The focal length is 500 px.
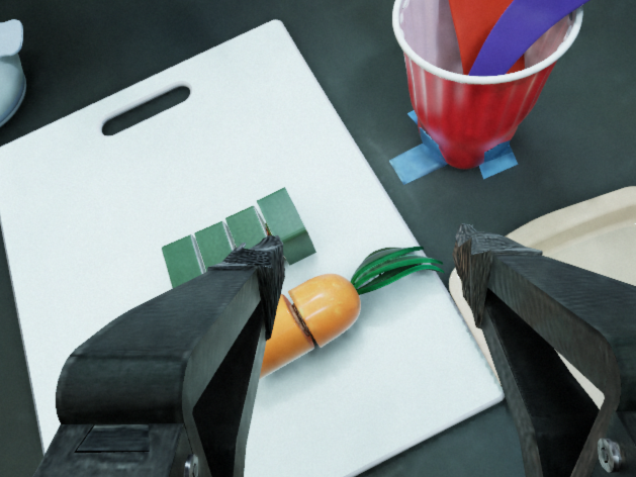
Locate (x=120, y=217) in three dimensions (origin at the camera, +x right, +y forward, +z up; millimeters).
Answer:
(-151, 386, 16)

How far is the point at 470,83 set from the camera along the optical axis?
0.256 m

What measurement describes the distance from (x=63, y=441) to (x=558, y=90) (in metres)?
0.395

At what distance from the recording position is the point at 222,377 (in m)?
0.119

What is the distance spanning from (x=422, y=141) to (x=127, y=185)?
231 mm

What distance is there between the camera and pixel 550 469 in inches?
3.99

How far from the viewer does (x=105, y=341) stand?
8.3cm

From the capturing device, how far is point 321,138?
1.261ft

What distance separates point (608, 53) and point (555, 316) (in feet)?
1.223

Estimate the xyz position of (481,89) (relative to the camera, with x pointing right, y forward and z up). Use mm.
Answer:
(87, 265, 79)

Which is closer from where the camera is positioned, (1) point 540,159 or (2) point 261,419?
(2) point 261,419

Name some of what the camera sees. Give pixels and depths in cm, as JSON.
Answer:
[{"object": "orange toy carrot", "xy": [335, 312], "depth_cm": 28.8}]

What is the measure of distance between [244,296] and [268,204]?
215 mm

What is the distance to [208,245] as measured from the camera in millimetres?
318

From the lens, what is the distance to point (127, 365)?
0.077 m

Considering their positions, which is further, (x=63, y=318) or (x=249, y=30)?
(x=249, y=30)

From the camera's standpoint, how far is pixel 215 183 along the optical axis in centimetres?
38.4

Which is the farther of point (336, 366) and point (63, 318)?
point (63, 318)
